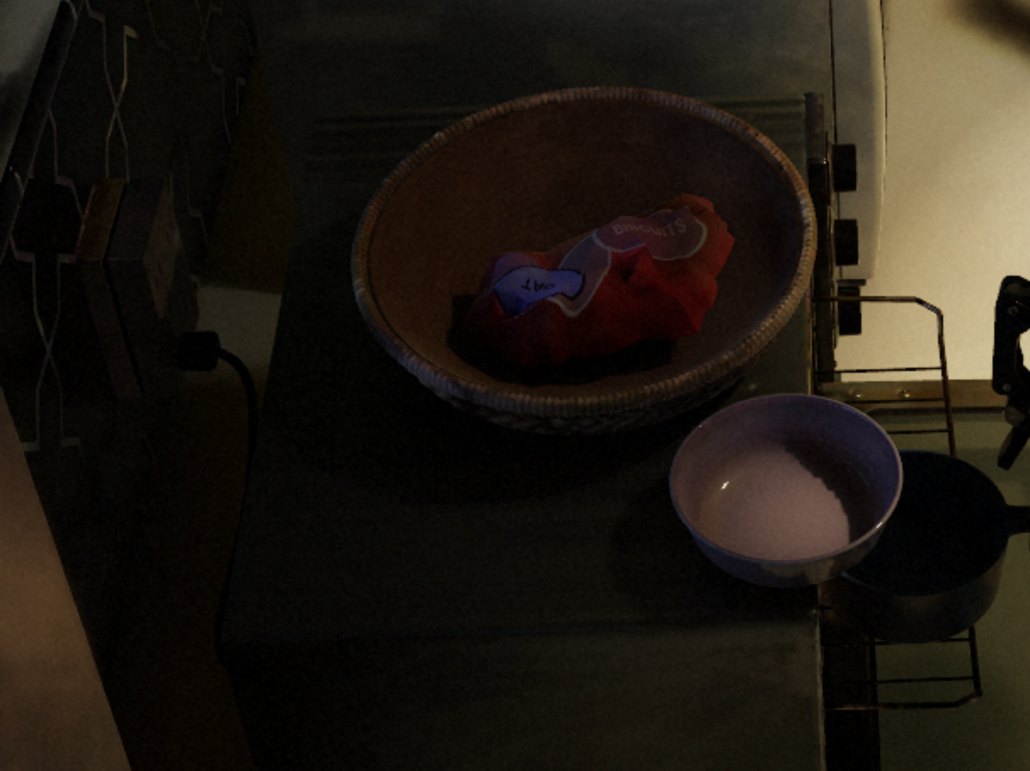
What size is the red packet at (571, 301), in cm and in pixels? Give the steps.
Physical size ≈ 15.4 cm
Edges: (463, 337), (731, 250)
Apparent size = √((731 - 463)² + (337 - 250)²) = 282 px
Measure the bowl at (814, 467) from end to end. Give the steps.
Physical size ≈ 11.6 cm
Edges: (669, 490), (901, 490)
Apparent size = 901 - 669 = 232 px
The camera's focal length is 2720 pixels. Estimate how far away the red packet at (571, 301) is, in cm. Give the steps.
Depth = focal length × physical size / apparent size = 2720 × 15.4 / 282 = 148.5 cm
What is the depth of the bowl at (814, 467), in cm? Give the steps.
Depth = focal length × physical size / apparent size = 2720 × 11.6 / 232 = 136.0 cm
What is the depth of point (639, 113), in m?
1.555
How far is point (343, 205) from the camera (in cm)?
158.0
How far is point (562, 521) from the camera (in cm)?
139.5
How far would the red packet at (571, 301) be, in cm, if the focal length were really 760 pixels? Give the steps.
Depth = focal length × physical size / apparent size = 760 × 15.4 / 282 = 41.5 cm
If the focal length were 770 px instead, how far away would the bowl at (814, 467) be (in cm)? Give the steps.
Depth = focal length × physical size / apparent size = 770 × 11.6 / 232 = 38.5 cm
